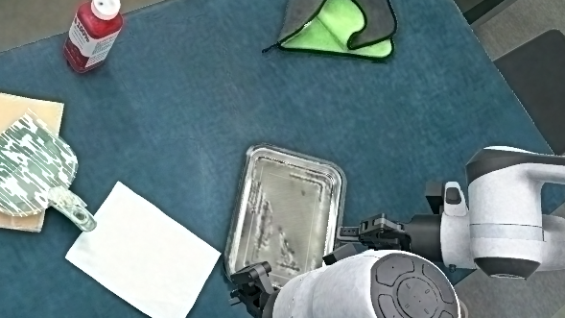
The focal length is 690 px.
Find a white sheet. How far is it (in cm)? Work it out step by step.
Location: (138, 260)
Edge pixels: (119, 296), (173, 220)
Size in pixels = √((173 - 119)² + (296 - 220)²) = 93 px
Physical size ≈ 14.8 cm
Distance = focal length × physical size / size in pixels = 690 × 14.8 / 93 = 109.8 cm
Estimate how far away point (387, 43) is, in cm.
145.8
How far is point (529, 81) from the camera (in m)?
2.017
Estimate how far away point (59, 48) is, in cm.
118.5
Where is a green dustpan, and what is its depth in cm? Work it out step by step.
Location: (23, 182)
Edge pixels: (7, 214), (68, 145)
Size in pixels = √((68 - 7)² + (214 - 145)²) = 92 px
Physical size ≈ 13.8 cm
Distance = focal length × physical size / size in pixels = 690 × 13.8 / 92 = 103.5 cm
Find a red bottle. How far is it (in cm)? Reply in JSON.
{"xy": [82, 57], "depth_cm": 112.4}
